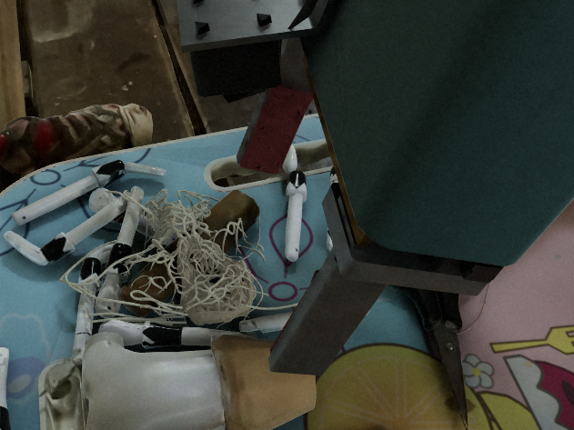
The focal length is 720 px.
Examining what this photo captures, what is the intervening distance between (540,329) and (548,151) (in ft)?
0.892

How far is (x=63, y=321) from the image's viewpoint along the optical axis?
383mm

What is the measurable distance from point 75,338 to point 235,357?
93mm

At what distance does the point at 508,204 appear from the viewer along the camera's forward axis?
5.68 inches

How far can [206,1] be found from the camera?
19.4cm

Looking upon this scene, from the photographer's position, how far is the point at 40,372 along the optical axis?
0.361m

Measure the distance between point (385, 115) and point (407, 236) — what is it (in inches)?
0.99

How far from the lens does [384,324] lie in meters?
0.384

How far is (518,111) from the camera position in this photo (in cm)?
12.7

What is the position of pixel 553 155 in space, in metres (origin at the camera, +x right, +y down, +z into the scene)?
(0.051, -0.011, 0.136)

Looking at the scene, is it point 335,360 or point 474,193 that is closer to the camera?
point 474,193

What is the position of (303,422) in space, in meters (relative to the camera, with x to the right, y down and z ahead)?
(0.008, 0.099, 0.344)

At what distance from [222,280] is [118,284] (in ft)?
0.183

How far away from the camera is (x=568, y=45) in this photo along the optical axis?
11.8 centimetres

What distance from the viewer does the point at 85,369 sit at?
1.064 feet

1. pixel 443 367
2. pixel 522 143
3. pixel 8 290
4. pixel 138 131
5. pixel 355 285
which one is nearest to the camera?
pixel 522 143
